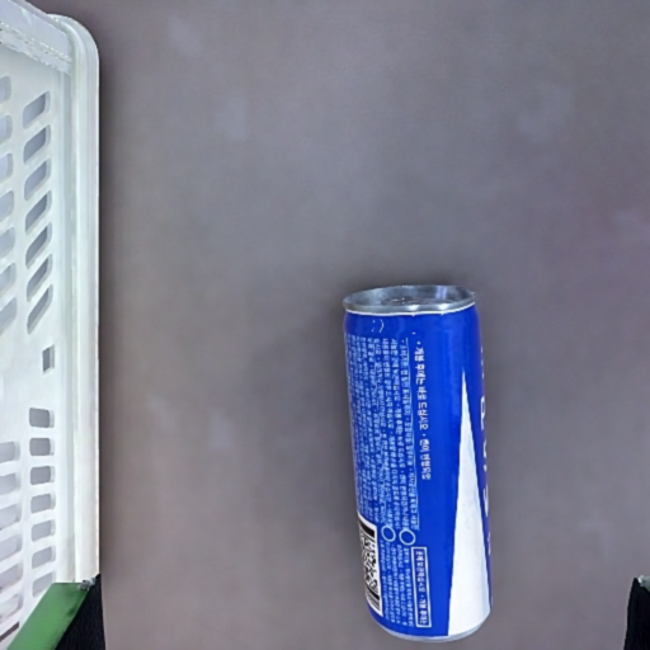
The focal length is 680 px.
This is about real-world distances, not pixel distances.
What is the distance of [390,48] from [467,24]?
0.103ft

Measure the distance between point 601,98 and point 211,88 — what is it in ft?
0.509

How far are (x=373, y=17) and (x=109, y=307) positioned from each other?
160 mm

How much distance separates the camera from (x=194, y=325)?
0.289 m

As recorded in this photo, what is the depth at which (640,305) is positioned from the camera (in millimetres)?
286

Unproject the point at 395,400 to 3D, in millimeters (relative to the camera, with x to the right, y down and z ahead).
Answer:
(25, 27, 242)

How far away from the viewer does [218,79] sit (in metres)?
0.268

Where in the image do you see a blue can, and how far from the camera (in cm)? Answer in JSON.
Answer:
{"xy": [422, 465], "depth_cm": 24.4}

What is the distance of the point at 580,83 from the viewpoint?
0.268 meters

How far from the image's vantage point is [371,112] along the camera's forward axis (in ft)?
0.888

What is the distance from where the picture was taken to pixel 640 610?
0.346 feet

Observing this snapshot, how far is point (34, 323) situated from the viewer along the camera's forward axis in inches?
9.52

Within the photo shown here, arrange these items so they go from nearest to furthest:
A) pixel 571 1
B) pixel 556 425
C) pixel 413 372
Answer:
pixel 413 372, pixel 571 1, pixel 556 425

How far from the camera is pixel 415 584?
25.5 cm

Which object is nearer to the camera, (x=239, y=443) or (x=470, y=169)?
(x=470, y=169)

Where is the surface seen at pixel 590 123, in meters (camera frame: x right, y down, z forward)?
(0.107, -0.081, 0.271)

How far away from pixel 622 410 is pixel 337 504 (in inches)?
5.21
